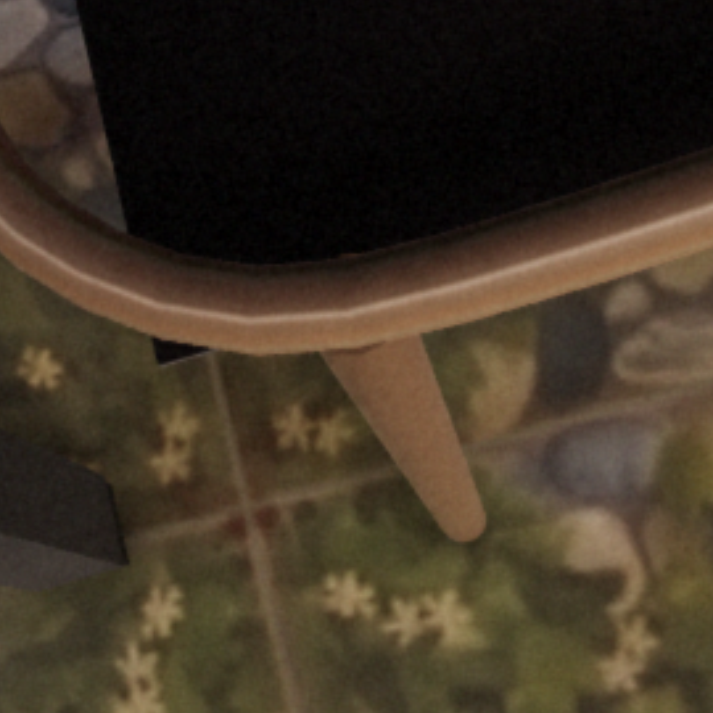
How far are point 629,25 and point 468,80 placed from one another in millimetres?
34

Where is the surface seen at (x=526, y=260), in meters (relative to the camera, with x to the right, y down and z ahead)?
(0.029, -0.017, 0.227)

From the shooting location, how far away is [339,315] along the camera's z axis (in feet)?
0.755

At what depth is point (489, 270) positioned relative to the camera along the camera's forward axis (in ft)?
0.747

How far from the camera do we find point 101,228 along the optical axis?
24.2cm

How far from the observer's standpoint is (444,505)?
44.3 centimetres

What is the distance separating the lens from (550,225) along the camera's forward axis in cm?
22.8

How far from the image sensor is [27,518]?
1.513 ft

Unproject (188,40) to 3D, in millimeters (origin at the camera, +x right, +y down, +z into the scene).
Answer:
(-37, -70, 286)

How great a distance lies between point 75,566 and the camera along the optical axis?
1.744 feet

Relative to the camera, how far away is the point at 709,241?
23.0 cm

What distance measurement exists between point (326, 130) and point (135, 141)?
42mm

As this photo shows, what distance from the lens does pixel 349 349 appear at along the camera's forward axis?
236 mm

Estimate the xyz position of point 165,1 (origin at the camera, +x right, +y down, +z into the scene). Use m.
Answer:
(-0.043, -0.080, 0.289)

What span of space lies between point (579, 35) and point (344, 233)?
63 mm
